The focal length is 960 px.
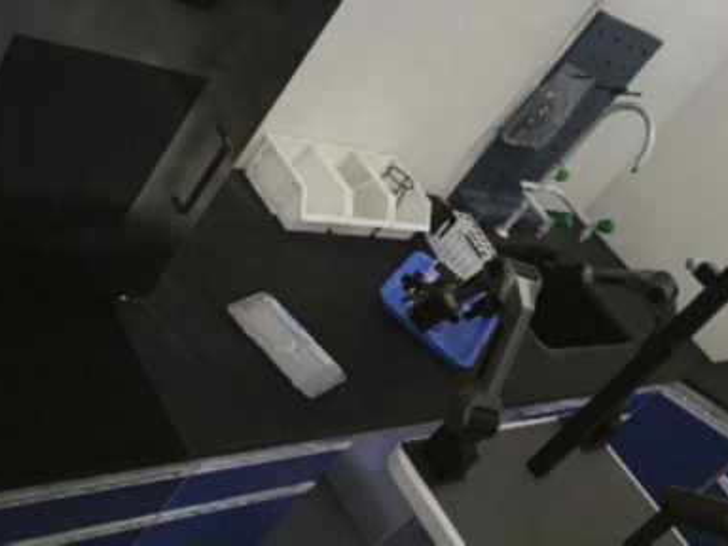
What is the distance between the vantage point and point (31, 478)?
133.2cm

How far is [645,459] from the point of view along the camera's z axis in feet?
10.676

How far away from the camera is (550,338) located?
3179mm

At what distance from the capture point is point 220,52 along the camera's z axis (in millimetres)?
1355

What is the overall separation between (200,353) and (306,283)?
0.438 meters

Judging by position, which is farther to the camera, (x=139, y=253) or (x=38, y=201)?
(x=139, y=253)

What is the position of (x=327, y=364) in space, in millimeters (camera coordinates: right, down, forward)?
(-75, 185, 1938)

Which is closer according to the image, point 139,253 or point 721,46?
point 139,253

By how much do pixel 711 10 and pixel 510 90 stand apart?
2.527ft

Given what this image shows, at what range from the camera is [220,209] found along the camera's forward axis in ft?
7.014

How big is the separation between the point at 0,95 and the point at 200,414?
645mm

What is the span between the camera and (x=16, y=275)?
147.9 cm

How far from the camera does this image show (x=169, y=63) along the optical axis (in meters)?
1.321

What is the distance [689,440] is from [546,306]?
64.6cm

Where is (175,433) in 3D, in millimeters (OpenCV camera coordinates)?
(-305, 259, 1555)

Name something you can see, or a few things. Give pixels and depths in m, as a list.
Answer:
- white test tube rack (459, 258): 2.566 m
- empty white bin (298, 207): 2.208 m
- translucent tray (273, 323): 1.936 m

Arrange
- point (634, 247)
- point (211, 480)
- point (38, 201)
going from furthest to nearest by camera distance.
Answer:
1. point (634, 247)
2. point (211, 480)
3. point (38, 201)

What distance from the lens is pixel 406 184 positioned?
258.8 cm
